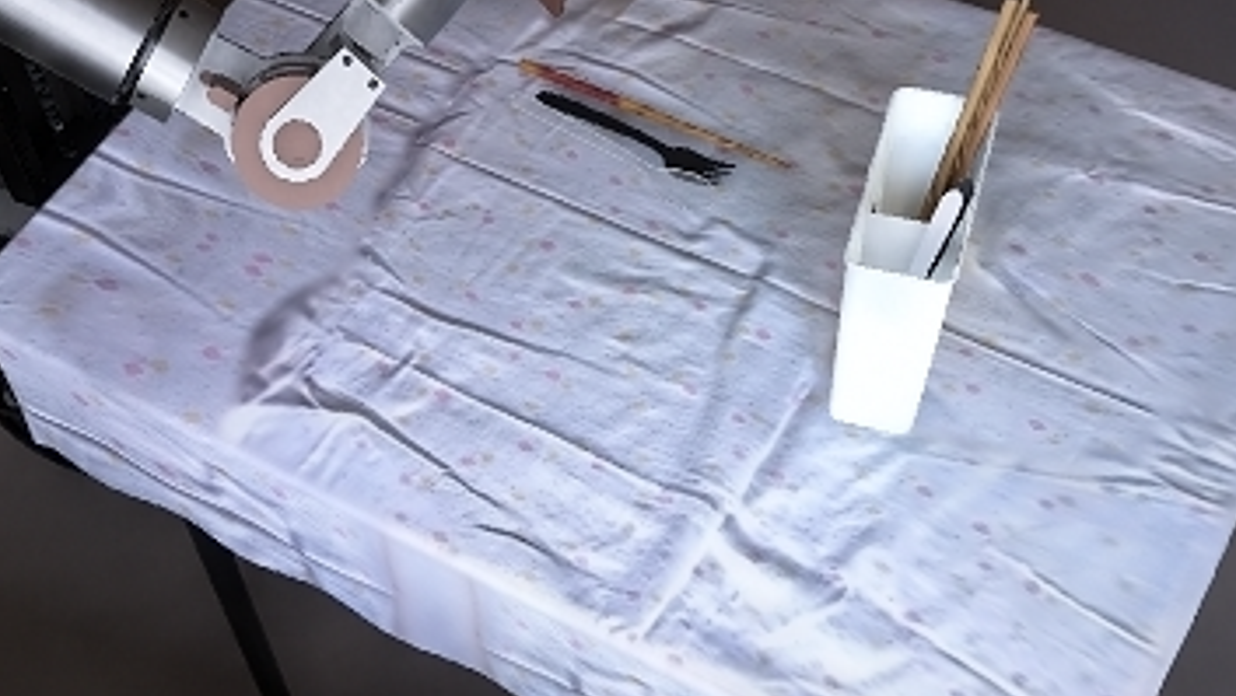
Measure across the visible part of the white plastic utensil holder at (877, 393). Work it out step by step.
Physical size ≈ 21.7 cm
Opposite edges: (861, 426), (944, 94)
Size in the image = √((944 - 861)² + (426 - 94)²) = 342 px
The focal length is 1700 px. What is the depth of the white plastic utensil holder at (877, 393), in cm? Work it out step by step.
Distance = focal length · physical size / size in the image = 1700 · 21.7 / 342 = 107.9 cm
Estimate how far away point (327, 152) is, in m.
0.827
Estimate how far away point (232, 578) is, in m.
1.635
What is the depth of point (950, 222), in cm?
103.1
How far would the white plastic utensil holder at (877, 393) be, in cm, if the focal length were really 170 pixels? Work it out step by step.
Distance = focal length · physical size / size in the image = 170 · 21.7 / 342 = 10.8 cm
